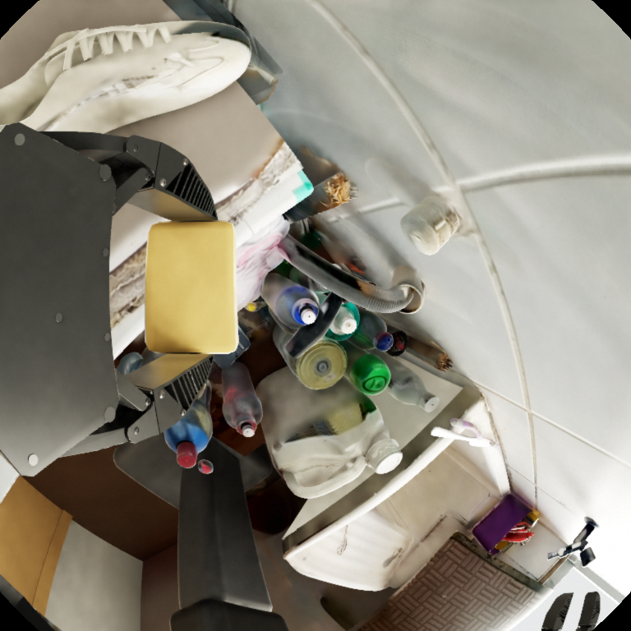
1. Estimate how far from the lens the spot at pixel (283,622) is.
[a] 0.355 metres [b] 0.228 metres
[a]
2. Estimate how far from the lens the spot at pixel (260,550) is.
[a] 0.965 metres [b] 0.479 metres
[a]
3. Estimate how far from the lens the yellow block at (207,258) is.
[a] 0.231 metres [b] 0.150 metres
[b]
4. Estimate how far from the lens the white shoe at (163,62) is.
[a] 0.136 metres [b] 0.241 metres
[a]
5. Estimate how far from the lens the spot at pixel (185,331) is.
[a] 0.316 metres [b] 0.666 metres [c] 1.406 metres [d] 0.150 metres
[d]
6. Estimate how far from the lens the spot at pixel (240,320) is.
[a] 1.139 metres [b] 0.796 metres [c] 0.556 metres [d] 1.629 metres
[c]
